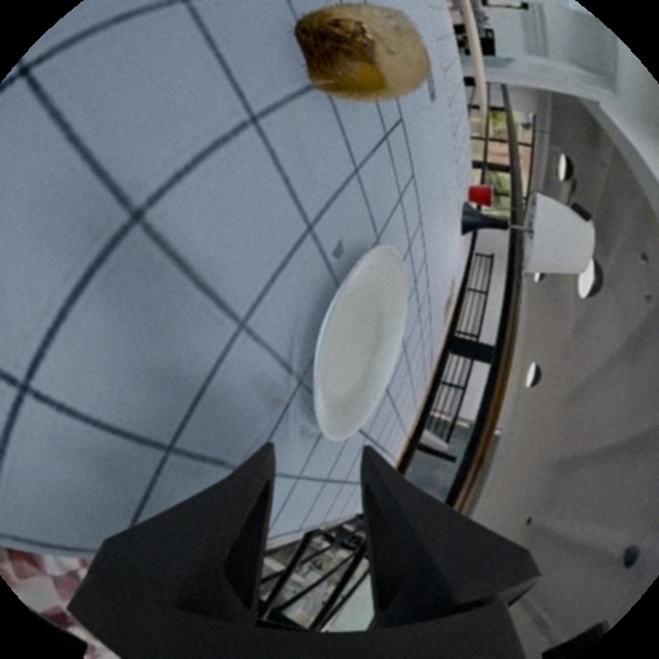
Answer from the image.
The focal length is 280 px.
<question>Verify: the table lamp at (555, 243) has smaller depth from the camera than the white plate at (349, 390). Write 1 for yes and 0 for no.</question>
<answer>0</answer>
<question>At what distance from the camera does the cup at (478, 194) appear?</question>
<answer>0.675 metres.</answer>
<question>Of the two, the point at (337, 10) and the point at (556, 247), which one is farther back?</question>
<answer>The point at (556, 247).</answer>
